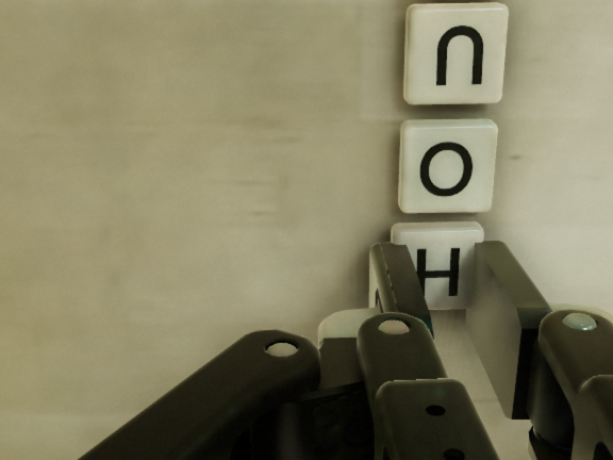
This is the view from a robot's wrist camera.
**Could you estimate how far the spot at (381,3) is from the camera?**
Looking through the camera, the spot at (381,3) is about 0.154 m away.

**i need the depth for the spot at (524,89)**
The distance between the lens and the spot at (524,89) is 0.160 m.

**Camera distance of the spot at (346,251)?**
The distance between the lens and the spot at (346,251) is 0.172 m.

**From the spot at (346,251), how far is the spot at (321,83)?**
The spot at (346,251) and the spot at (321,83) sit about 0.037 m from each other.

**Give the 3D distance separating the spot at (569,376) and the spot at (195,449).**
Between the spot at (569,376) and the spot at (195,449), the distance is 0.054 m.

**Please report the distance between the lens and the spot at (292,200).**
The spot at (292,200) appears at a camera distance of 0.167 m.

